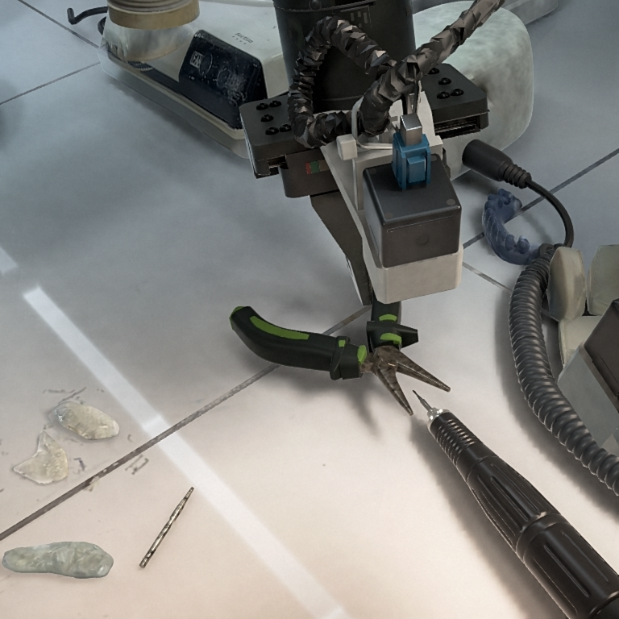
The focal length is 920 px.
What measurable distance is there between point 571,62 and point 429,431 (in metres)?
0.359

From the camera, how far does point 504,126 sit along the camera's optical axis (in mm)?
544

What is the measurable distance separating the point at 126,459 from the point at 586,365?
0.765 ft

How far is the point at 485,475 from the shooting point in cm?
35.9

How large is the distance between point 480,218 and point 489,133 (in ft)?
0.185

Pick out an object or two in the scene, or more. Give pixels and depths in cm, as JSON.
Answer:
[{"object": "translucent resin scrap", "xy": [81, 416], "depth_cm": 42.7}, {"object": "black micromotor handpiece", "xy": [583, 587], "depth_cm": 31.4}, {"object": "black cable plug", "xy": [479, 155], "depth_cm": 52.2}, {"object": "dark blue dental model", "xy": [501, 248], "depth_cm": 48.5}]

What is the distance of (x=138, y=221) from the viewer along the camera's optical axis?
0.554 meters

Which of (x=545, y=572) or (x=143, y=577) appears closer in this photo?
(x=545, y=572)

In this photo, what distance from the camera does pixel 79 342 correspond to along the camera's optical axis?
47.6 centimetres

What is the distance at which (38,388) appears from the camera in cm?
45.4

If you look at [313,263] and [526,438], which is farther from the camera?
[313,263]

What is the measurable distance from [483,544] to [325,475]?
2.86 inches

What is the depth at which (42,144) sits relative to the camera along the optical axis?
0.640 m

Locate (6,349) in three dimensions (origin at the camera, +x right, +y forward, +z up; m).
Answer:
(-0.157, 0.479, -0.021)

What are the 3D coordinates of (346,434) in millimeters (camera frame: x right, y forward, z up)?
(16, 408, -55)

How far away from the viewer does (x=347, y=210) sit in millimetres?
399

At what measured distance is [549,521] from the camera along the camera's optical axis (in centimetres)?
33.5
